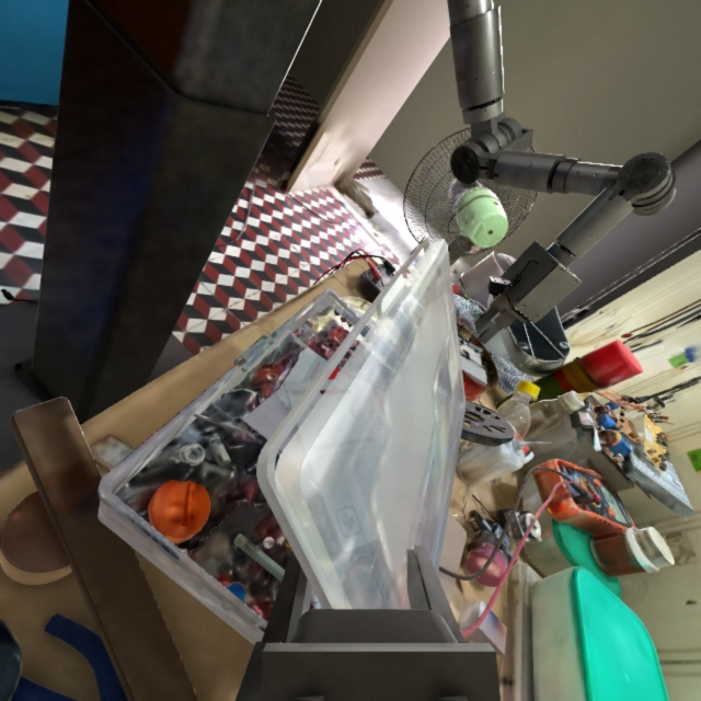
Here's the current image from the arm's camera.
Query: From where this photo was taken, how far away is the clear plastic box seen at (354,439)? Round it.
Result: approx. 11 centimeters
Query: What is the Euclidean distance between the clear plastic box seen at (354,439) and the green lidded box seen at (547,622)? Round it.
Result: approx. 43 centimeters
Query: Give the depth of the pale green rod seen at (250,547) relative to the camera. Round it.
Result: approx. 19 centimeters
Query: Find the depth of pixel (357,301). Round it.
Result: approx. 54 centimeters
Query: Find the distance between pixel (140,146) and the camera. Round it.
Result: approx. 37 centimeters
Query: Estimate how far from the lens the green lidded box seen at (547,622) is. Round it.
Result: approx. 38 centimeters
